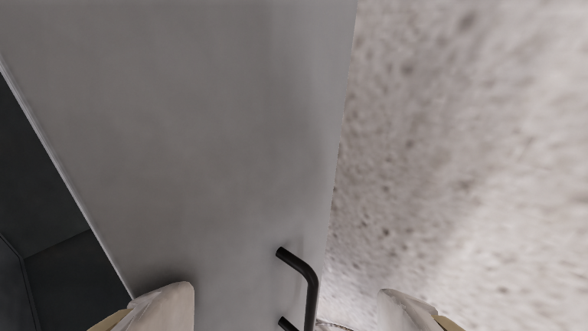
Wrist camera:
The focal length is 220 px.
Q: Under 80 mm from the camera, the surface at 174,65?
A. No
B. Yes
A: B
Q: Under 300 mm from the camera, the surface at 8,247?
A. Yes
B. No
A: B
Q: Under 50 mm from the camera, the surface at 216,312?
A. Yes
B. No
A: B
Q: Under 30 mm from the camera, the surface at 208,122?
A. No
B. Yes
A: A
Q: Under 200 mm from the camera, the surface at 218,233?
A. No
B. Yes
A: B
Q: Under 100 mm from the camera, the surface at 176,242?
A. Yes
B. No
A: A
